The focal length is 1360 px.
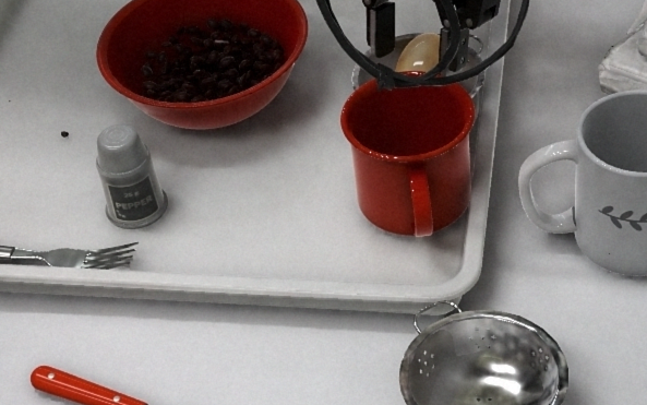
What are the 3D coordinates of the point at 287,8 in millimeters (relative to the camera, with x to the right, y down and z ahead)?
(-28, -152, 1066)

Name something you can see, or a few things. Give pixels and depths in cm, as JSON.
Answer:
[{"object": "grey shaker", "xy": [122, 187], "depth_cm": 95.6}, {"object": "steel colander", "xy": [460, 361], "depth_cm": 85.1}, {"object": "white mug", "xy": [631, 188], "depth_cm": 84.6}]

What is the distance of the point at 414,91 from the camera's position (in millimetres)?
953

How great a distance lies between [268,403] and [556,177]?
277mm

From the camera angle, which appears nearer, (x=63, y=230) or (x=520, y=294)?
(x=520, y=294)

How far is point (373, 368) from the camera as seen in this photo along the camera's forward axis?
34.44 inches

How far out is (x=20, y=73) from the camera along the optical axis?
112.6 cm

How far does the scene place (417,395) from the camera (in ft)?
2.698

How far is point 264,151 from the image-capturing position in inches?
40.42

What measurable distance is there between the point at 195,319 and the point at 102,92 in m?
0.260

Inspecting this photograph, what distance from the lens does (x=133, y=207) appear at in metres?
0.970

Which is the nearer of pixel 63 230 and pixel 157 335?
pixel 157 335

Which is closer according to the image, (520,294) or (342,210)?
(520,294)

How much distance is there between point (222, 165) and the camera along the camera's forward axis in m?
1.020

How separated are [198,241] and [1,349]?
0.507 feet

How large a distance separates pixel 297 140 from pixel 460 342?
249 mm

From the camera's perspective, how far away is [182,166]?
3.360 feet

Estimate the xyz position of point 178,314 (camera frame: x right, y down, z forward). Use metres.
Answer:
(-0.099, 0.077, 0.926)
